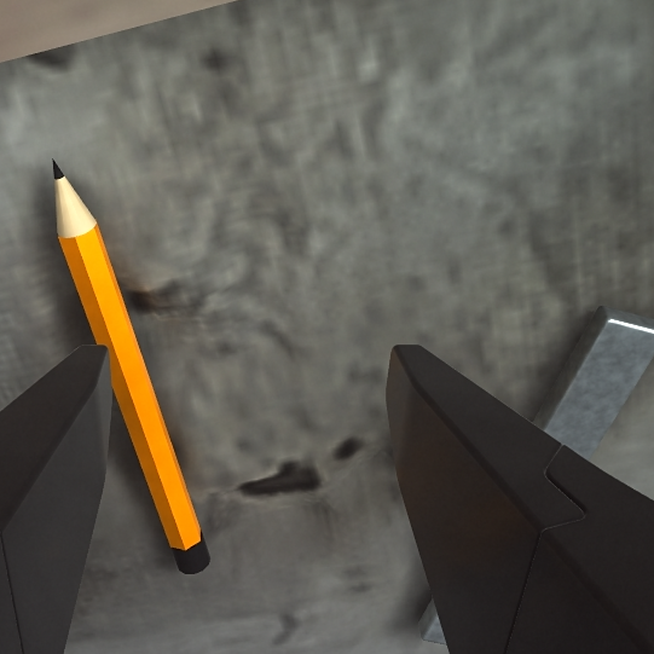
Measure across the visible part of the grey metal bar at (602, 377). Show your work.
Real size ~ 1.5 cm
Edges: (569, 357), (629, 394)
Size in pixels = sqrt((629 - 569)**2 + (394 - 357)**2) = 70 px
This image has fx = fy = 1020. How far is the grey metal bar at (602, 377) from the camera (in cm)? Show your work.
Depth = focal length * real size / size in pixels = 1020 * 1.5 / 70 = 21.9 cm
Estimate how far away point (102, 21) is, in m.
0.149
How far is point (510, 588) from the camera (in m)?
0.103
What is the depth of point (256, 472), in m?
0.233
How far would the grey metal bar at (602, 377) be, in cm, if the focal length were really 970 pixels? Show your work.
Depth = focal length * real size / size in pixels = 970 * 1.5 / 70 = 20.8 cm
